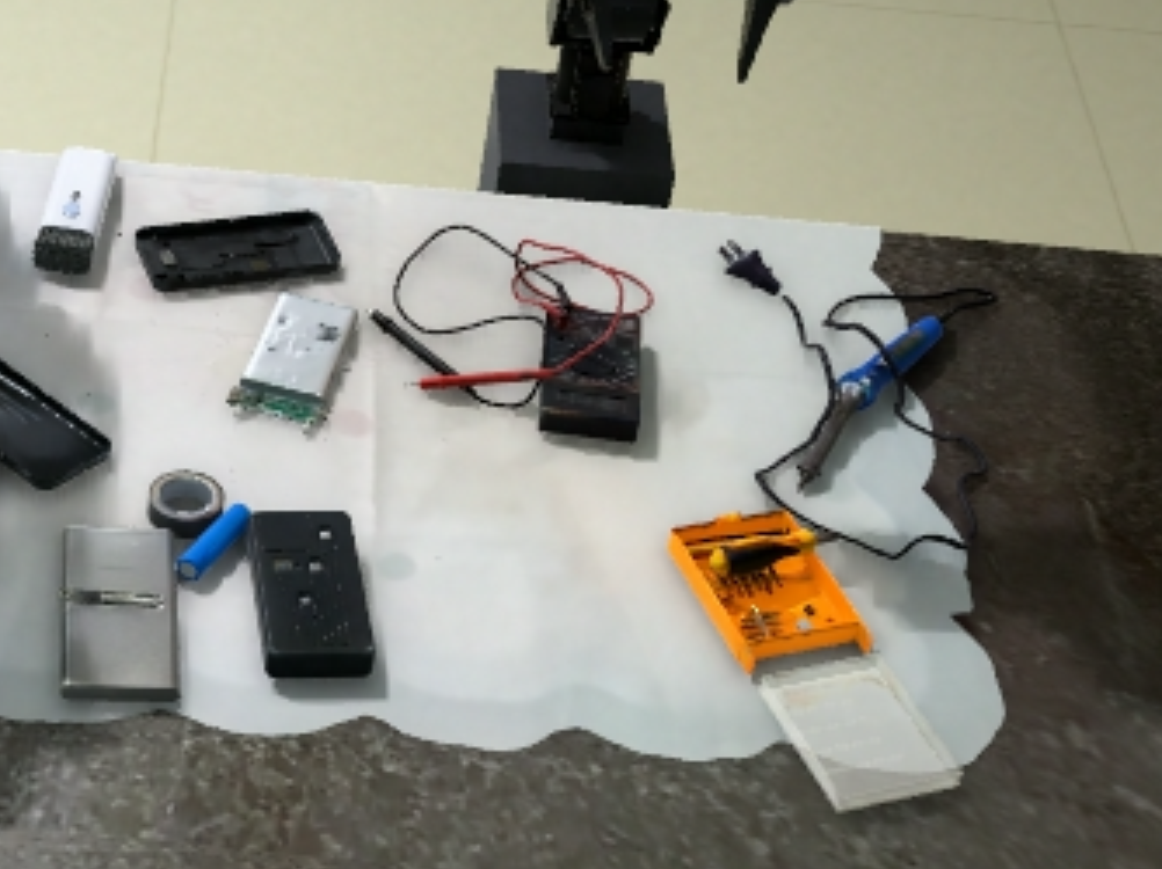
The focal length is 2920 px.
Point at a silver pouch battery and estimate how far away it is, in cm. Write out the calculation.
Location: (293, 366)
Opposite edges: (254, 348), (333, 372)
Span in pixels = sqrt((333 - 254)^2 + (372 - 348)^2) = 83 px
Real span ≈ 6.0 cm
Depth = focal length * real span / span in pixels = 2920 * 6.0 / 83 = 211.1 cm
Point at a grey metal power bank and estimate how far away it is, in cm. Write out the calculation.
Location: (106, 662)
Opposite edges: (62, 613), (177, 613)
Span in pixels = 177 - 62 = 115 px
Real span ≈ 7.3 cm
Depth = focal length * real span / span in pixels = 2920 * 7.3 / 115 = 185.4 cm
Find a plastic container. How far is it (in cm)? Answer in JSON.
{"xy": [895, 749], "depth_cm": 182.7}
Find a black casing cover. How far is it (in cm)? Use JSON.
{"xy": [64, 436], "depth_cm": 200.0}
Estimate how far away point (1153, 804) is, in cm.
181.0
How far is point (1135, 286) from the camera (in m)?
2.25
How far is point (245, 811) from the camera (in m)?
1.74
